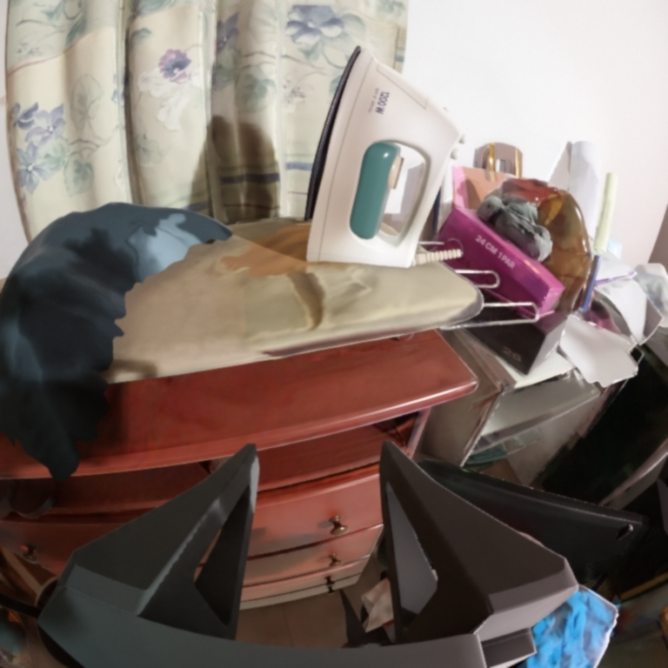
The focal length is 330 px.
> does the red drawer located at (352,570) sit further than 40 cm away from the lens
True or false?
true
> Looking at this photo, what's the depth of the surface at (271,560)?
47.7 cm
> What's the as-the-crow-flies distance from the blue pen located at (591,274) to the red drawer located at (352,570)?
90.2 cm
